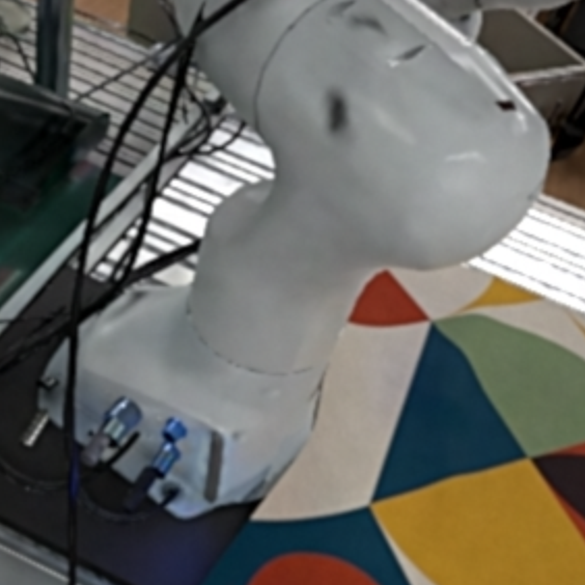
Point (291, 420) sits fifty-eight centimetres from the camera.
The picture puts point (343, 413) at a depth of sixty-nine centimetres.
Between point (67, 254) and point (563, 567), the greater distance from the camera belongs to point (67, 254).
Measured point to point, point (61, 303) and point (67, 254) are eight centimetres apart.
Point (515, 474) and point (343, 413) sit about sixteen centimetres from each other.
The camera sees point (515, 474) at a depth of seventy-one centimetres.
